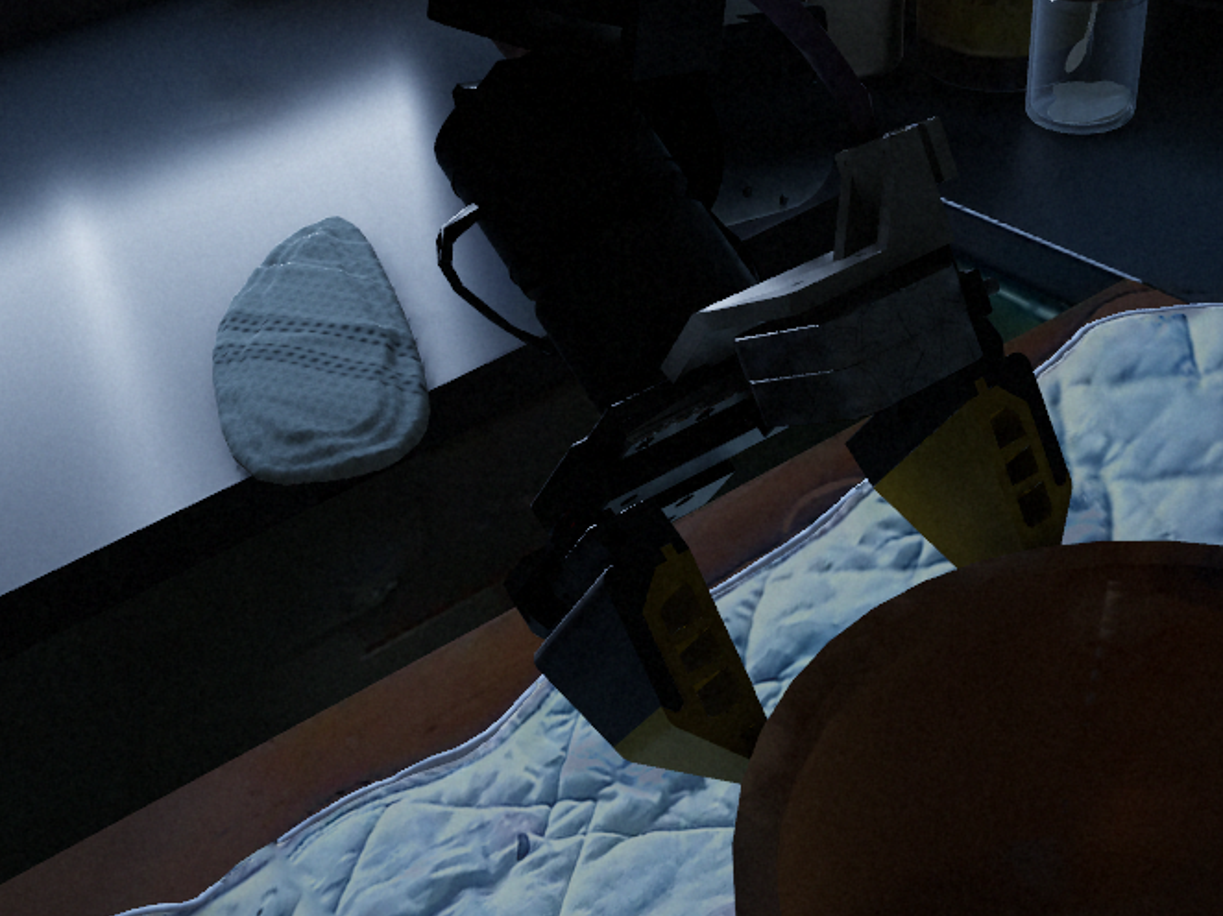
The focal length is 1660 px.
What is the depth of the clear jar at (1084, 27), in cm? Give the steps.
Physical size ≈ 6.6 cm
Edges: (1030, 24), (1143, 32)
Apparent size = √((1143 - 1030)² + (32 - 24)²) = 113 px
Depth = focal length × physical size / apparent size = 1660 × 6.6 / 113 = 97.0 cm
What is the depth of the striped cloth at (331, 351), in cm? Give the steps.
Physical size ≈ 11.5 cm
Edges: (214, 396), (408, 322)
Apparent size = √((408 - 214)² + (396 - 322)²) = 208 px
Depth = focal length × physical size / apparent size = 1660 × 11.5 / 208 = 91.8 cm
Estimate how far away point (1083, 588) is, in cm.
45.1
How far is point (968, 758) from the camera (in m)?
0.482
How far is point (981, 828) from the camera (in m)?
0.504
